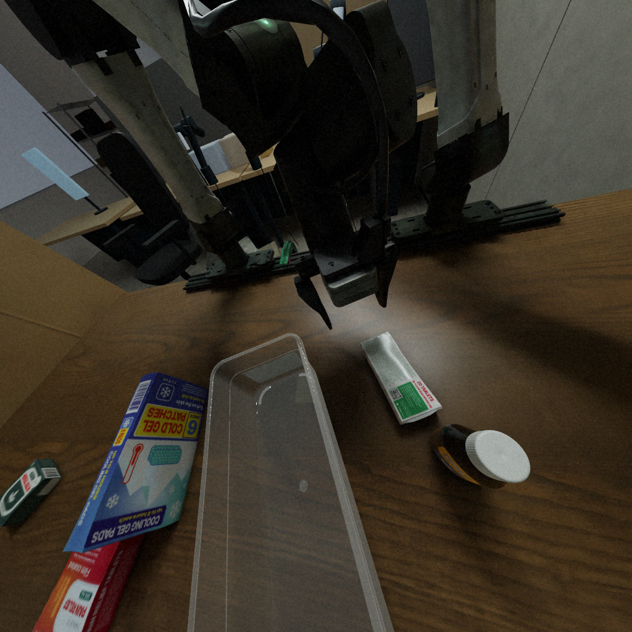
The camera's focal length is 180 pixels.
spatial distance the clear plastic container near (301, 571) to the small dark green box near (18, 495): 483 mm
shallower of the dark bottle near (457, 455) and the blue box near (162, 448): The dark bottle
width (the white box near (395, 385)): 52 mm
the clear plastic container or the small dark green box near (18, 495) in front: The clear plastic container
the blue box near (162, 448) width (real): 116 mm
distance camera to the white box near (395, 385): 246 mm
